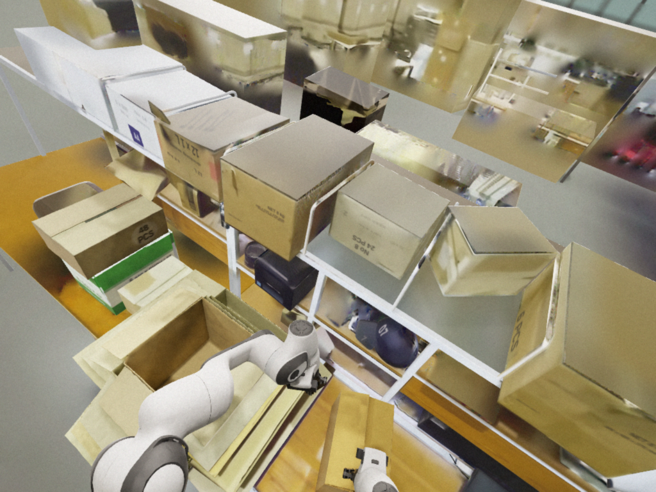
The cardboard box seen at (x=387, y=216) and the white carton seen at (x=83, y=66) differ in depth, and the closer of them is the cardboard box.
The spot at (x=387, y=363) appears at a camera distance of 1198 millimetres.
The spot at (x=329, y=186) appears at a camera distance of 1050 millimetres.
The spot at (x=136, y=380) is at a depth of 1009 millimetres.
